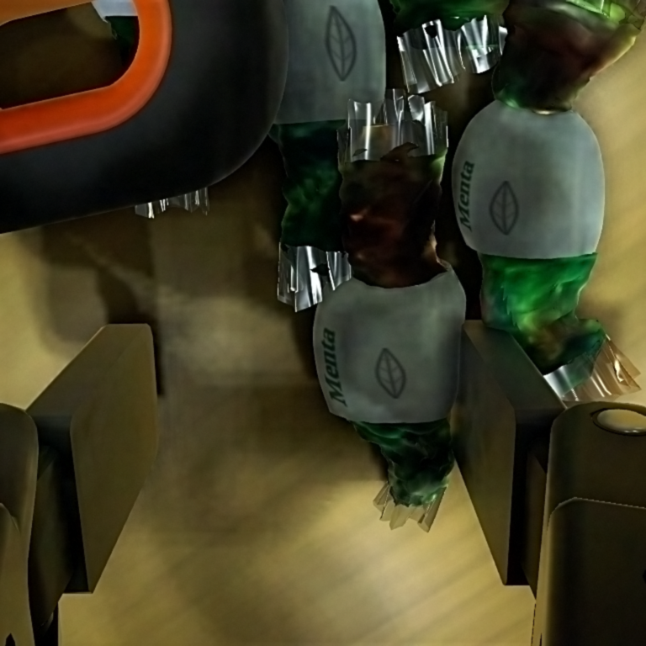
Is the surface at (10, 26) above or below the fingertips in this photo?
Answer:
Above.
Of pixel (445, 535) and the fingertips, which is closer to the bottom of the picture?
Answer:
Pixel (445, 535).
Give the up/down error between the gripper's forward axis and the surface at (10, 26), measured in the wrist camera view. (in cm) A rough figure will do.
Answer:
Up by 5 cm.
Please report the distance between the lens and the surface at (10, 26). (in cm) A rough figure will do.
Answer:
Around 10 cm.
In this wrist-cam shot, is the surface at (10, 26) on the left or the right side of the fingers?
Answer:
Left.
